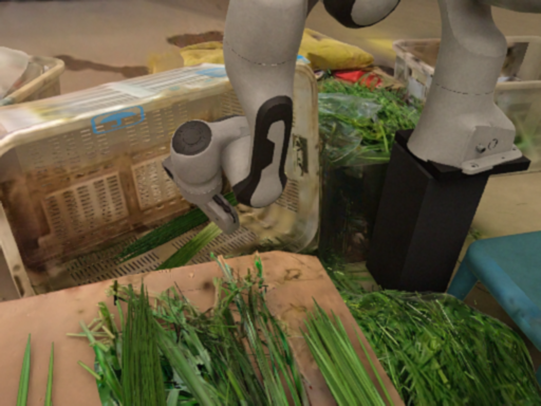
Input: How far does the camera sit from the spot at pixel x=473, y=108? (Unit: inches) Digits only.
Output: 33.1
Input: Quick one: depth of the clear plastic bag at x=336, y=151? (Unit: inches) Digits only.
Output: 41.7
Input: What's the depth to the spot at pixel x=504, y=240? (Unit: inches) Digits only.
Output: 38.1
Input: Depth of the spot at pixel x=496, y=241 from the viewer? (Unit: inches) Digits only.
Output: 38.0
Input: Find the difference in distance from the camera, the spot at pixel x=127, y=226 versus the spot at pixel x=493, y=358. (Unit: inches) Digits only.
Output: 18.7
